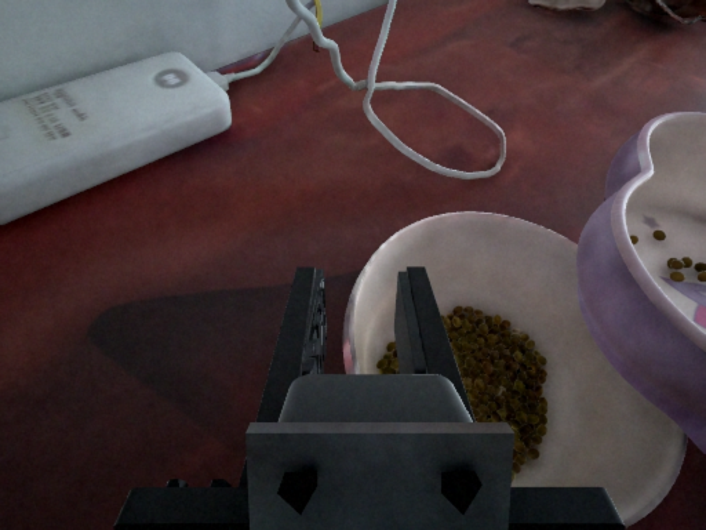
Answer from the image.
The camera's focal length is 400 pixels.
sensor-to-white charging cable at (330, 46) distance: 16.7 centimeters
the white rectangular block at (152, 100) distance to camera: 24.1 centimeters
the surface at (695, 360) camera distance: 9.3 centimeters
d_depth(the surface at (526, 126), the surface at (640, 474)): 18.9 centimeters
the surface at (113, 450) or the surface at (344, 198) in front: the surface at (113, 450)
Euclidean distance the white rectangular block at (152, 100) to the surface at (695, 360): 27.6 centimeters
